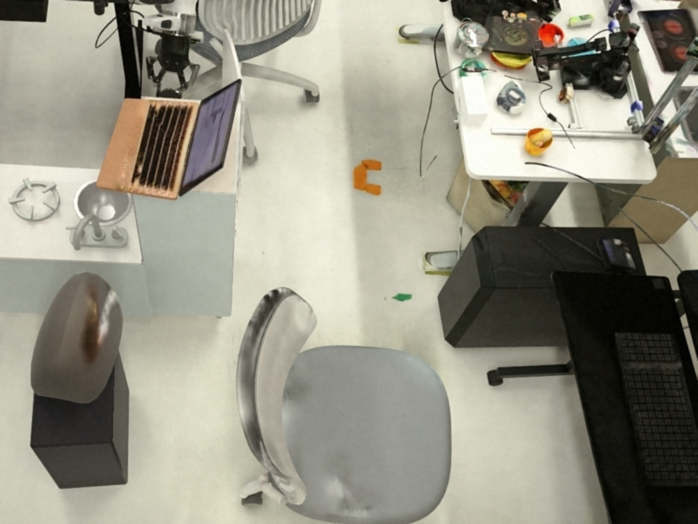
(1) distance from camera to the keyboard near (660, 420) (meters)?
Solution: Around 2.09 m
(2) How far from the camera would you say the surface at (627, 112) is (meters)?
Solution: Around 2.64 m
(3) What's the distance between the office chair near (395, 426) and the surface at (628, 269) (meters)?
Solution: Around 0.87 m
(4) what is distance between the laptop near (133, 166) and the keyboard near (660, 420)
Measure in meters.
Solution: Around 1.45 m
